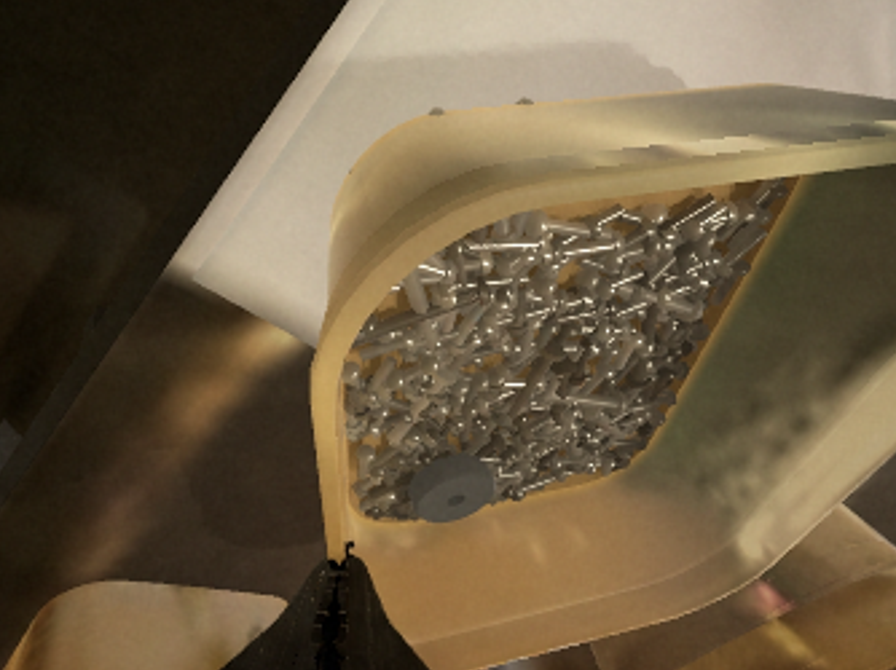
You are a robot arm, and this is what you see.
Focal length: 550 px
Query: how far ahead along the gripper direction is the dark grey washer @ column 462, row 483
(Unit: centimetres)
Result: 5.9 cm
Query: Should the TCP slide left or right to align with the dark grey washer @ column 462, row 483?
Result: right
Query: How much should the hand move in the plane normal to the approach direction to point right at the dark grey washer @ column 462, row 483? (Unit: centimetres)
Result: right: 3.8 cm, then down: 1.5 cm
